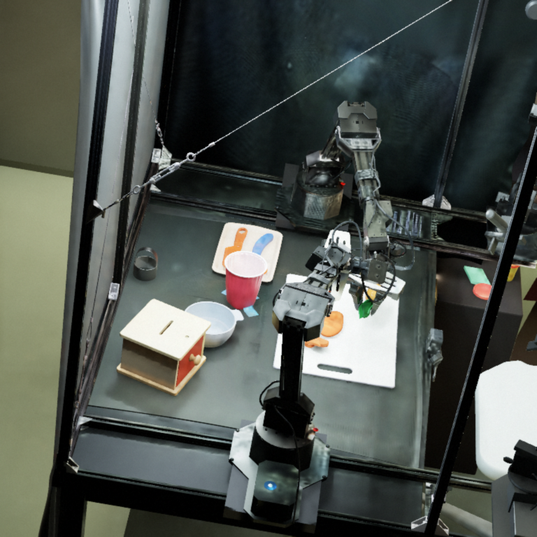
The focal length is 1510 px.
The estimated width of the round ring at (146, 261) is 0.2 feet.
The width of the red party cup at (239, 291) is 0.3 feet.
Depth-wise, of the mint green slab at (474, 277) and the red party cup at (239, 291), the nearer is the red party cup.
